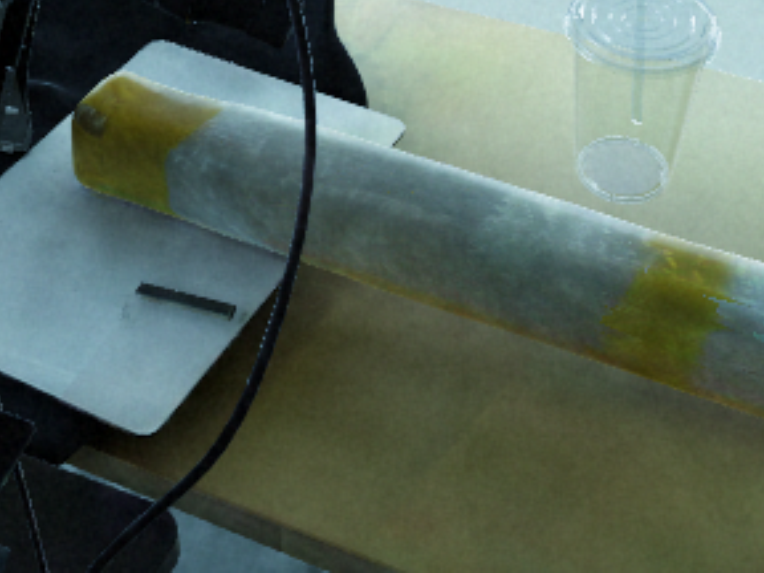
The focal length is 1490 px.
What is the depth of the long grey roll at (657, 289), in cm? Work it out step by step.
Physical size ≈ 7.6 cm
Opposite edges: (629, 373), (675, 236)
Size in the image = √((675 - 629)² + (373 - 236)²) = 145 px
Depth = focal length · physical size / size in the image = 1490 · 7.6 / 145 = 78.1 cm
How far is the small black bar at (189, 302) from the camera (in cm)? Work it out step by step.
Physical size ≈ 5.8 cm
Opposite edges: (136, 289), (233, 313)
Size in the image = √((233 - 136)² + (313 - 289)²) = 100 px
Depth = focal length · physical size / size in the image = 1490 · 5.8 / 100 = 86.4 cm
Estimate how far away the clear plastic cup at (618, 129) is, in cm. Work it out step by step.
Physical size ≈ 6.6 cm
Opposite edges: (573, 123), (683, 139)
Size in the image = √((683 - 573)² + (139 - 123)²) = 111 px
Depth = focal length · physical size / size in the image = 1490 · 6.6 / 111 = 88.6 cm
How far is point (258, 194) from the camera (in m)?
0.836
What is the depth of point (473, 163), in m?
0.957
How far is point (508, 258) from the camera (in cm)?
78.4
